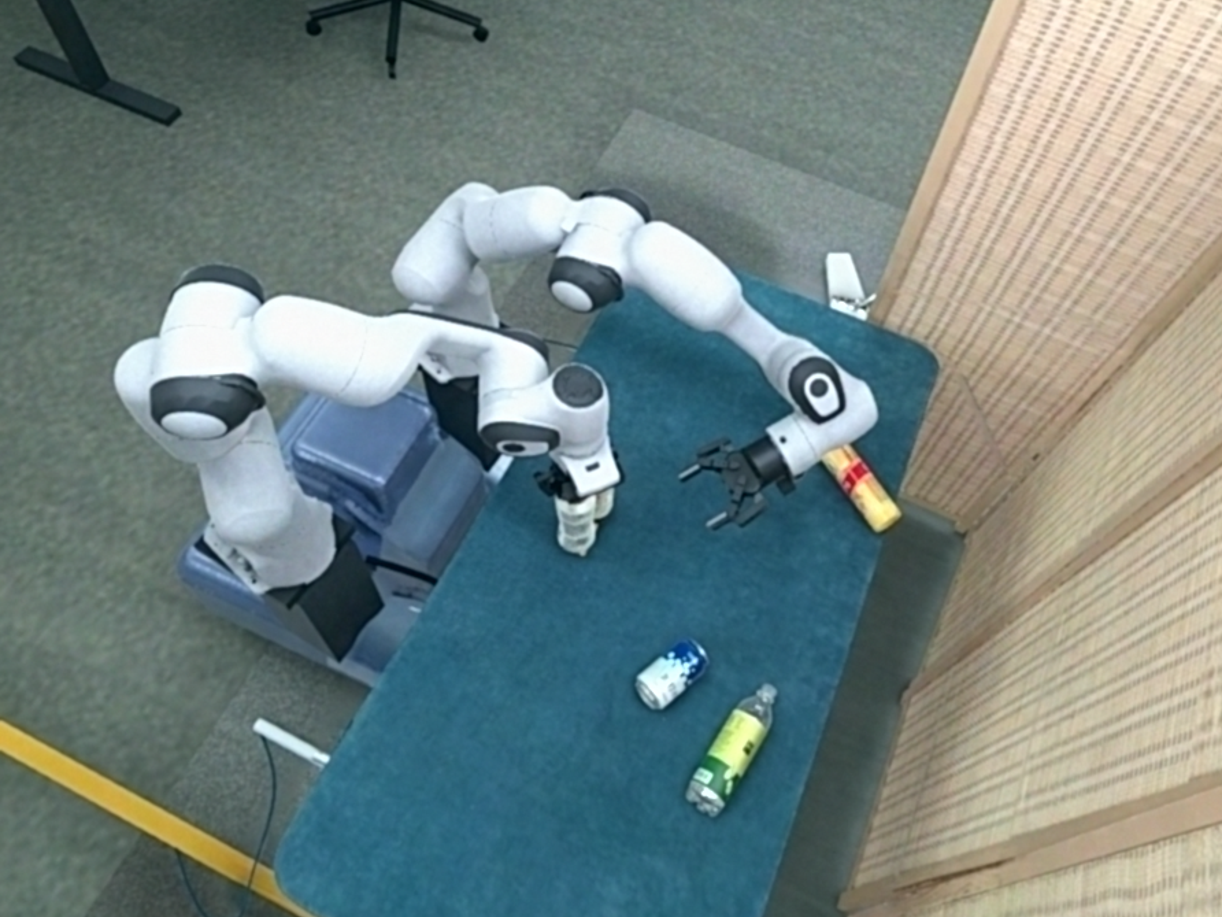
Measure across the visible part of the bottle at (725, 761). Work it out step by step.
Actual span ≈ 22.2 cm
Edge pixels: (698, 808), (771, 686)
Apparent span = sqrt((771 - 698)^2 + (808 - 686)^2) = 142 px
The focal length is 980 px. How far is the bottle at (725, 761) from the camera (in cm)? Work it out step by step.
Depth = focal length * actual span / apparent span = 980 * 22.2 / 142 = 153.2 cm
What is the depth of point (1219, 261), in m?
1.68
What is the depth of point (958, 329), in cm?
210.1
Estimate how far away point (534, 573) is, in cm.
175.2
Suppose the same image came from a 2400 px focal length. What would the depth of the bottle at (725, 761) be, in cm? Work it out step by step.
Depth = focal length * actual span / apparent span = 2400 * 22.2 / 142 = 375.2 cm
